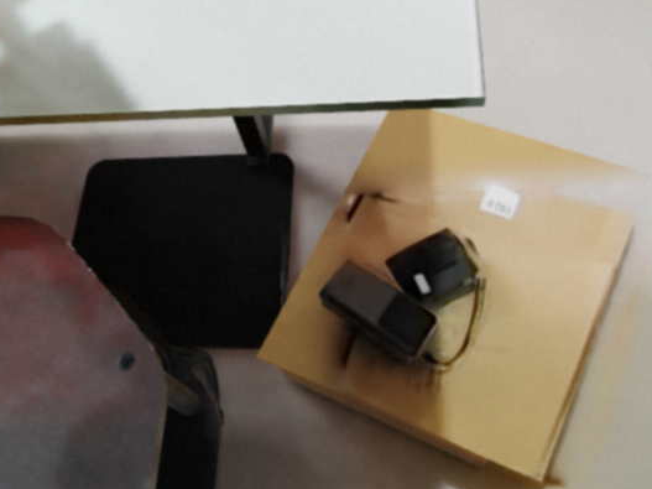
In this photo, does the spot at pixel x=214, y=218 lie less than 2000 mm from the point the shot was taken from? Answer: yes
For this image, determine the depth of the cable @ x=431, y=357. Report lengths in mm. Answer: 716 mm
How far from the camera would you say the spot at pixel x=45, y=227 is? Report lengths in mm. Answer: 478 mm
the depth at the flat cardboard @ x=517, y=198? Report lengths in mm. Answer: 807 mm
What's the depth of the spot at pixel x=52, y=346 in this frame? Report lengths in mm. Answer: 433 mm
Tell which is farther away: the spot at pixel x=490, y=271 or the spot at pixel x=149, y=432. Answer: the spot at pixel x=490, y=271
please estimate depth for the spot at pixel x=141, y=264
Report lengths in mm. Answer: 914 mm
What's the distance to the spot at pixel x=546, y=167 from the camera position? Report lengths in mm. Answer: 821 mm
